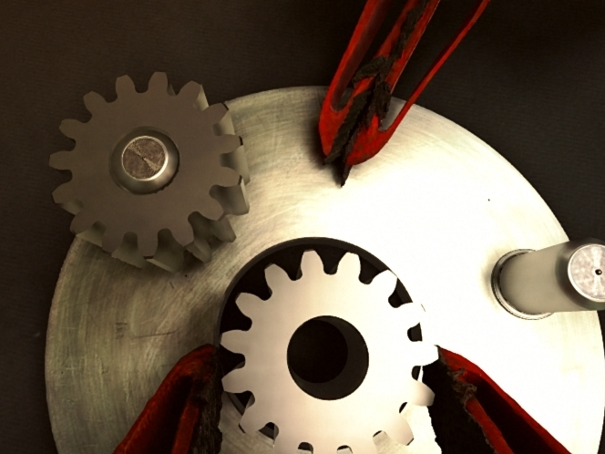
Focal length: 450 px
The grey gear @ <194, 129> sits 9.5 cm from the camera.
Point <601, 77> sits 14.0 cm from the camera.
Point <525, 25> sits 14.3 cm from the camera.
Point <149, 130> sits 9.6 cm from the camera.
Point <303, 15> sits 14.0 cm from the camera.
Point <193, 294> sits 11.2 cm from the camera.
